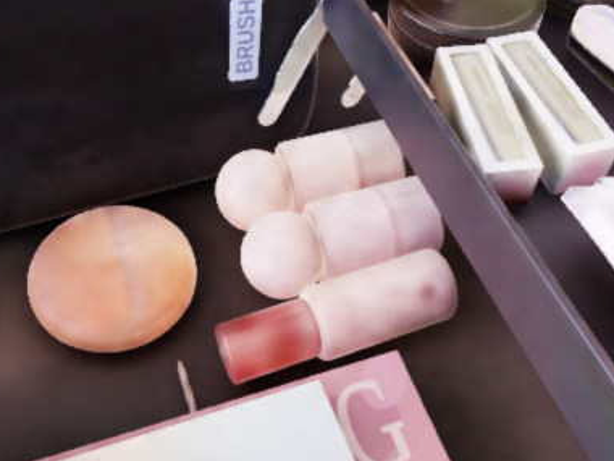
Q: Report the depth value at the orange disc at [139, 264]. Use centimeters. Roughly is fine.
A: about 32cm
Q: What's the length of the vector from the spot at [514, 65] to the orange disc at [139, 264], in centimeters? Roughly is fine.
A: about 18cm
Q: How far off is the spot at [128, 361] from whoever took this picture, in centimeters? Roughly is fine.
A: about 31cm
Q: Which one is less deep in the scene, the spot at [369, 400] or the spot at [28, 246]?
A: the spot at [369, 400]
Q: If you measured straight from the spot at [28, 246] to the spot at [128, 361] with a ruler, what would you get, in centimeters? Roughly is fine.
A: about 9cm
